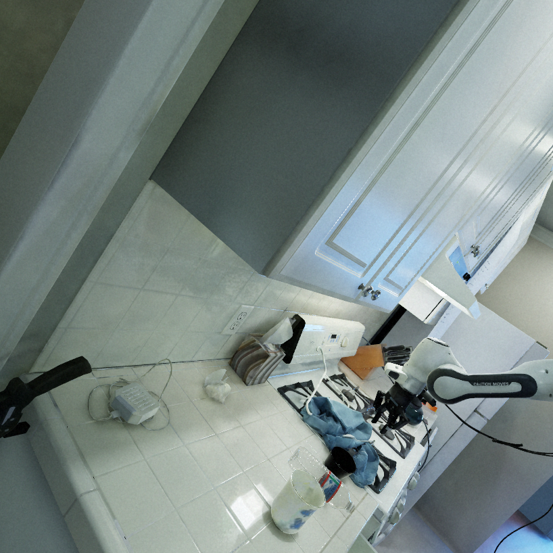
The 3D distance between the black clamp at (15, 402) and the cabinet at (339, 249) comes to 58 cm.
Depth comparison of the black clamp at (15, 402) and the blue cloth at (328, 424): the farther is the blue cloth.
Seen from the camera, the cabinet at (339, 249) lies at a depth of 62 cm.
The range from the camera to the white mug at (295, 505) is 76 cm.
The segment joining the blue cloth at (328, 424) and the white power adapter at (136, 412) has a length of 67 cm.
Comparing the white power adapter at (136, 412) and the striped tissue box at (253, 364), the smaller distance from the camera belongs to the white power adapter.
